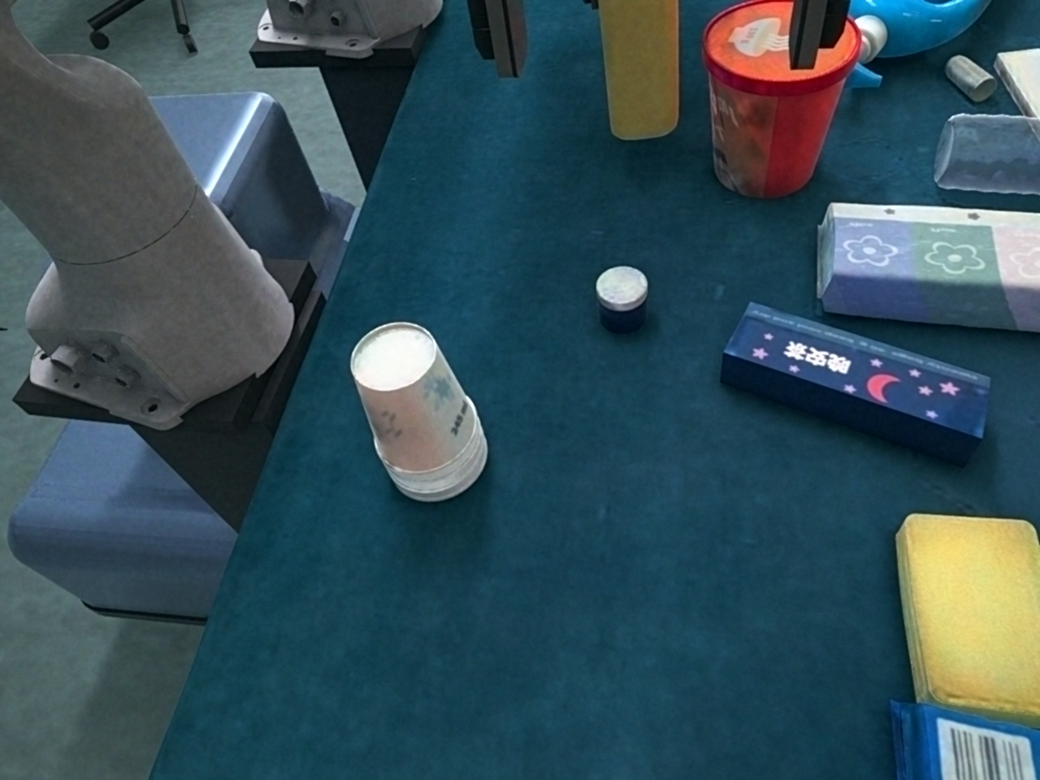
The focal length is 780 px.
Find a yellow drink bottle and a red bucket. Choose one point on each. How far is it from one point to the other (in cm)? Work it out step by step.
Yellow drink bottle: at (647, 39), depth ≈ 59.9 cm
Red bucket: at (764, 131), depth ≈ 61.4 cm
Offset across the image ≈ 11.6 cm
Depth offset = 61.4 - 59.9 = 1.5 cm
Straight-line distance = sqrt(offset across the image^2 + depth offset^2) = sqrt(11.6^2 + 1.5^2) = 11.7 cm
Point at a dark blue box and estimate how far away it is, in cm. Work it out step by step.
Location: (860, 376)
Opposite edges: (842, 425), (871, 339)
Apparent size = sqrt((871 - 842)^2 + (425 - 339)^2) = 91 px
True size ≈ 6.1 cm
Distance = focal length * true size / apparent size = 780 * 6.1 / 91 = 52.3 cm
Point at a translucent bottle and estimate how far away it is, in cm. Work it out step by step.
Location: (977, 166)
Opposite edges: (986, 191), (990, 115)
Apparent size = sqrt((990 - 986)^2 + (191 - 115)^2) = 76 px
True size ≈ 5.8 cm
Distance = focal length * true size / apparent size = 780 * 5.8 / 76 = 59.5 cm
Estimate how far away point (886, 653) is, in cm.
44.7
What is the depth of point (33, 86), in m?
0.41
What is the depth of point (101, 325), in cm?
55.3
